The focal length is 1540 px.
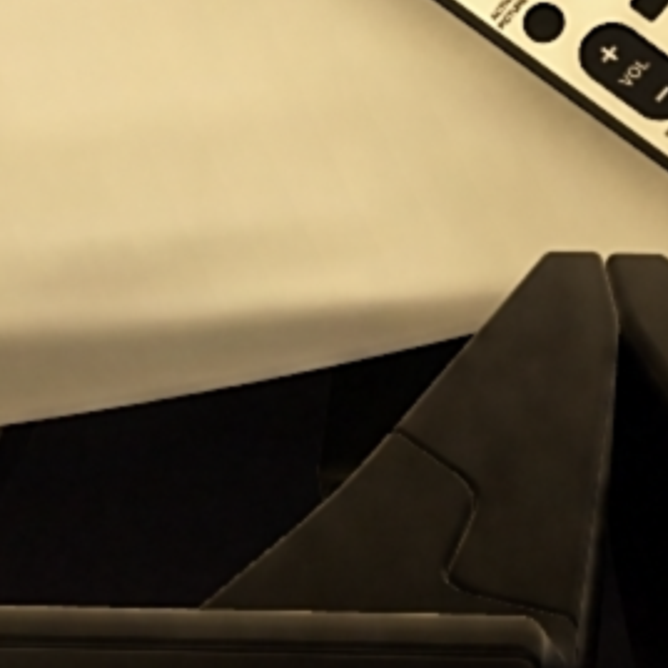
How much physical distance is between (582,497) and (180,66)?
0.754 ft

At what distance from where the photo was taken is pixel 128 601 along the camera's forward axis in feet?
4.413

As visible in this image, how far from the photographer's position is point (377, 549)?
67 mm

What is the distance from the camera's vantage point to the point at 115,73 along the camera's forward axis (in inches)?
11.48

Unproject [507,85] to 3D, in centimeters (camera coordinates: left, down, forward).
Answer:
(-3.3, -4.7, 28.6)

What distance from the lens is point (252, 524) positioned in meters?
1.293

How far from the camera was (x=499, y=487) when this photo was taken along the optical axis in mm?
72

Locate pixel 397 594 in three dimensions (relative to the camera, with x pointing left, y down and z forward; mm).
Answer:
(-3, 10, 63)

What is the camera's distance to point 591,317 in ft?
0.308

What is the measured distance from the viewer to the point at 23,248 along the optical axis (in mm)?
313

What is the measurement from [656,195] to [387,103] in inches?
2.19

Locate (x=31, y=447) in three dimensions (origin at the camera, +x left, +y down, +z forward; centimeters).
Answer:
(24.4, 9.0, 127.1)

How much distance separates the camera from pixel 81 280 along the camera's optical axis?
31.6 centimetres

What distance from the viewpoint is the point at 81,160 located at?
30.2 centimetres
